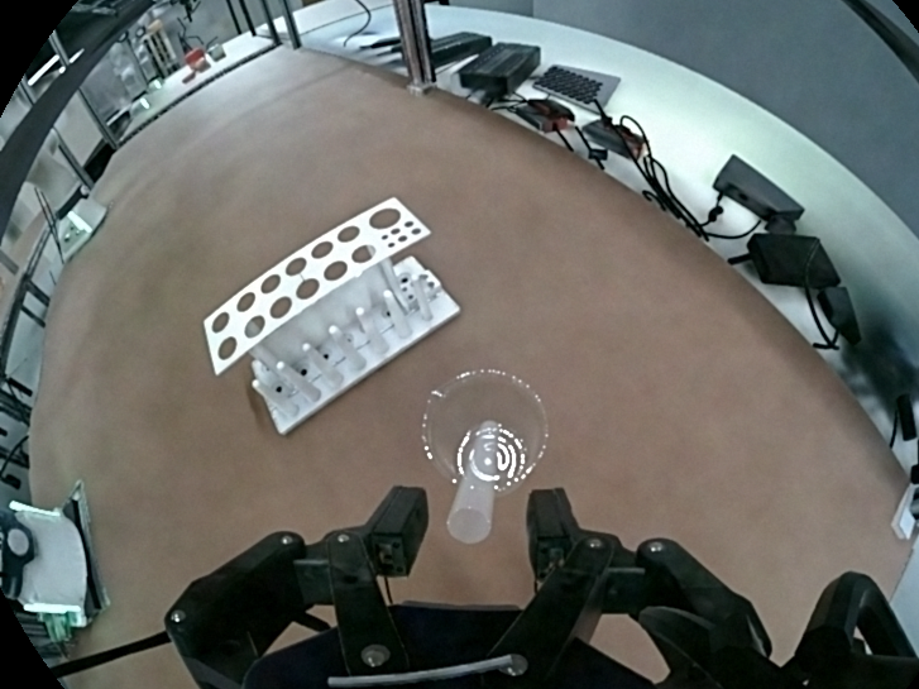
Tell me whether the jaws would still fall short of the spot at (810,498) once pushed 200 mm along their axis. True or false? False.
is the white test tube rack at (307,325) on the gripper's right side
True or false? False.
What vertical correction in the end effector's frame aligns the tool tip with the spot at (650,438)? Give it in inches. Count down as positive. 0.4
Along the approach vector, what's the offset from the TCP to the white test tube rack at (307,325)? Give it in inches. 6.8
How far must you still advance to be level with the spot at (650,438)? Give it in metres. 0.153
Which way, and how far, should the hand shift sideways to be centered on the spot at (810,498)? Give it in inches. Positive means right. 13.3
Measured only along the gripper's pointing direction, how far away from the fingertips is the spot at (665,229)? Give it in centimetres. 27.1
